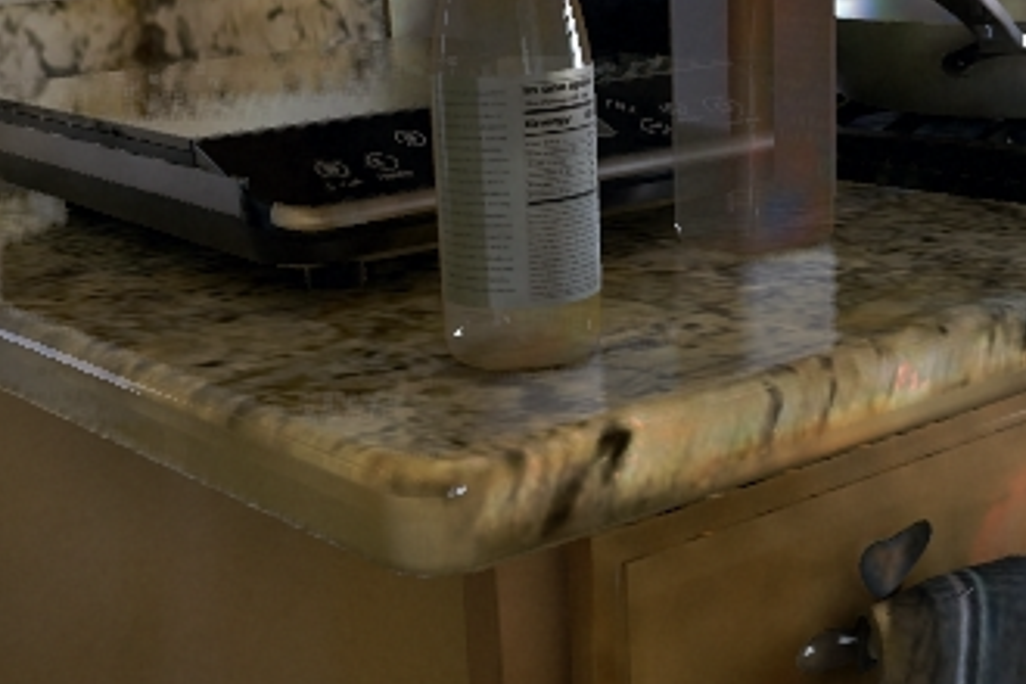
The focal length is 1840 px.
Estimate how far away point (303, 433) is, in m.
0.572
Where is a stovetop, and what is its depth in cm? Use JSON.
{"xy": [900, 141], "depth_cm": 90.1}
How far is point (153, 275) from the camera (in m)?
0.803
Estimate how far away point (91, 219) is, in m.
0.945
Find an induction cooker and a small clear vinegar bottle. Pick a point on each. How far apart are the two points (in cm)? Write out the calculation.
Induction cooker: pixel (359, 147), depth ≈ 76.0 cm
Small clear vinegar bottle: pixel (526, 119), depth ≈ 59.1 cm
Offset across the image ≈ 6.3 cm
Depth offset = 76.0 - 59.1 = 16.9 cm
Distance = sqrt(offset across the image^2 + depth offset^2) = sqrt(6.3^2 + 16.9^2) = 18.0 cm
